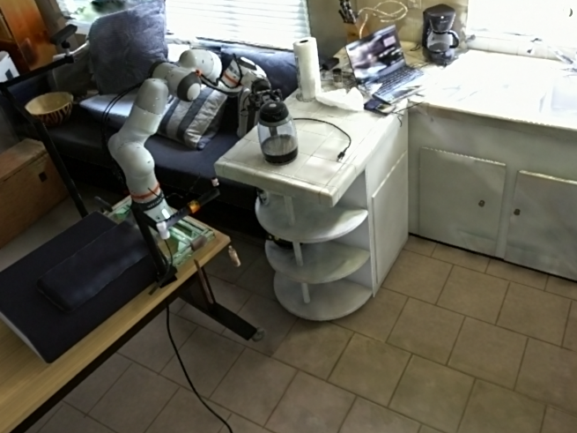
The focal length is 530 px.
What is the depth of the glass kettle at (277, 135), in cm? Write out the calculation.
Actual span ≈ 24.9 cm
Opposite edges: (273, 100), (280, 162)
Span in the image = sqrt((280 - 273)^2 + (162 - 100)^2) = 62 px
Depth = focal length * actual span / span in the image = 530 * 24.9 / 62 = 212.9 cm
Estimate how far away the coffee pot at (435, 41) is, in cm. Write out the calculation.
Actual span ≈ 16.1 cm
Opposite edges: (427, 41), (458, 39)
Span in the image = sqrt((458 - 427)^2 + (41 - 39)^2) = 31 px
Depth = focal length * actual span / span in the image = 530 * 16.1 / 31 = 275.3 cm
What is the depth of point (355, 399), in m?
2.362
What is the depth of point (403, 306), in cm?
273.4
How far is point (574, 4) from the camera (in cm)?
271.3
